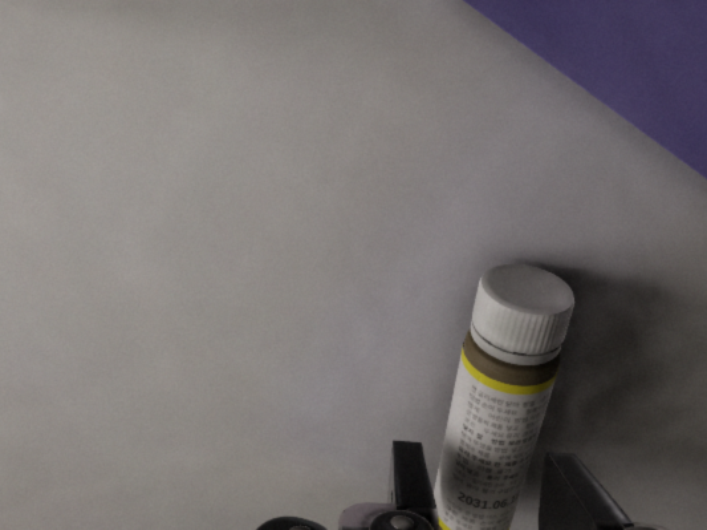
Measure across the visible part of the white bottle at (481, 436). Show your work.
Actual size ≈ 2.1 cm
Edge pixels: (447, 427), (533, 450)
Apparent size = sqrt((533 - 447)^2 + (450 - 427)^2) = 89 px
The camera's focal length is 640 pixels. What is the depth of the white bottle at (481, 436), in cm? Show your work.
Distance from the camera = focal length * actual size / apparent size = 640 * 2.1 / 89 = 15.1 cm
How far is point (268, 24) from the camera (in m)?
0.124
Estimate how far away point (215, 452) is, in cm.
18.7
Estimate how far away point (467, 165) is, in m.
0.136
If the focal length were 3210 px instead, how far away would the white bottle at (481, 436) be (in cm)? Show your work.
Distance from the camera = focal length * actual size / apparent size = 3210 * 2.1 / 89 = 75.7 cm
